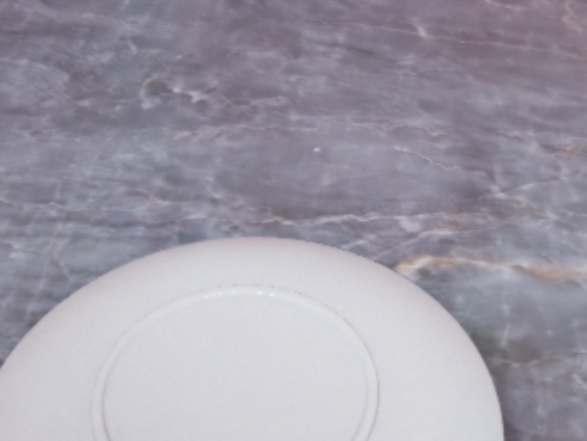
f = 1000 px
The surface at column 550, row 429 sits 367 mm from the camera.
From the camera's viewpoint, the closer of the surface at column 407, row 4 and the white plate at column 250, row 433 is the white plate at column 250, row 433.
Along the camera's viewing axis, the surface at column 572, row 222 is 448 mm out.
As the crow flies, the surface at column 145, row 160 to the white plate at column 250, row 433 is 201 mm.
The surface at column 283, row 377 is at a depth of 339 mm.
